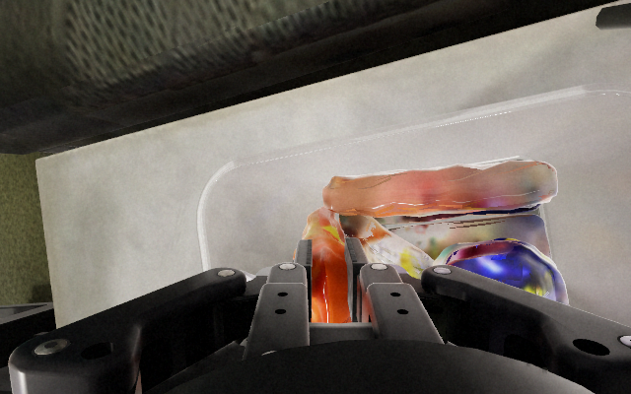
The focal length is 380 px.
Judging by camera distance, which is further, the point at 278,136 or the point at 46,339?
the point at 278,136

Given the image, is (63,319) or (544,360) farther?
(63,319)

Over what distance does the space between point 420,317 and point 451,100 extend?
214mm

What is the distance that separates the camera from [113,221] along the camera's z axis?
36.9cm

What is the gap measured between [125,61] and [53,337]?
0.409 metres

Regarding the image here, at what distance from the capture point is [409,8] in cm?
36.3

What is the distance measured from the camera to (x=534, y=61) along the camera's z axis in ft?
0.788

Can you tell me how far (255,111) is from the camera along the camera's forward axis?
0.311 metres

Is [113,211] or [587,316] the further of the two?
[113,211]

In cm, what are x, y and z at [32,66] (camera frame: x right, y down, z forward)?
(-33.4, -15.4, 44.4)

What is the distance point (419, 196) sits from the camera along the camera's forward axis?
190 mm

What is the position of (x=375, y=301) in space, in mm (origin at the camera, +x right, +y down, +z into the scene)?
(14, 24, 87)

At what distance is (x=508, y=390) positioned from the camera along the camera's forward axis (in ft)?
0.089

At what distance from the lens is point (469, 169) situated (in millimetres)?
186

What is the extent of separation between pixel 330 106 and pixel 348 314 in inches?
7.12

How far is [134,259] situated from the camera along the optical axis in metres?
0.361

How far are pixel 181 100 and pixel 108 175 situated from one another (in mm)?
180
